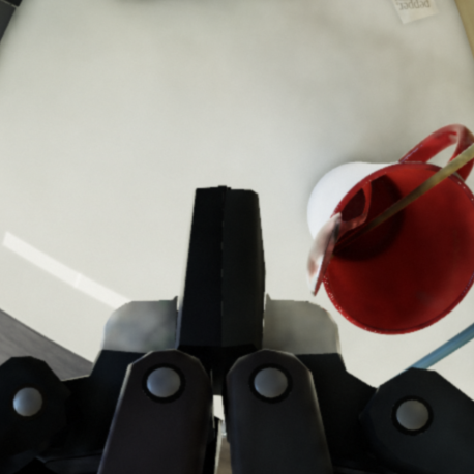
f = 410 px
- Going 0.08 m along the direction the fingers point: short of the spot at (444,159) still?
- Yes
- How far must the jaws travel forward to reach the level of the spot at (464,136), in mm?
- 109 mm
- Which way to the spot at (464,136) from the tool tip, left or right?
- Right
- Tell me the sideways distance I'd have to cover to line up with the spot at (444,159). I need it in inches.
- 6.3 in right
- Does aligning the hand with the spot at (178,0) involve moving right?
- No
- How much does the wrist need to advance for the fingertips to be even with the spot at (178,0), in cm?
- 24.0 cm
